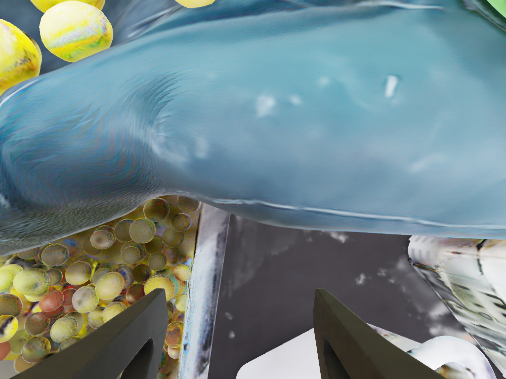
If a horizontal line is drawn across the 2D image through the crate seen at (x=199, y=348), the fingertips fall above it.
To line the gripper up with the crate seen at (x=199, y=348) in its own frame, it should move 4 cm to the left and 15 cm down.
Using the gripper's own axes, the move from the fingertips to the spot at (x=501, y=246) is 28 cm to the right, 11 cm down and 20 cm forward.
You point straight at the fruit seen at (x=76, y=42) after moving 8 cm to the left and 9 cm up.
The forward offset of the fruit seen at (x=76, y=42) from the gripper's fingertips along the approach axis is 7 cm.
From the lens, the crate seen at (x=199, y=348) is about 25 cm away.
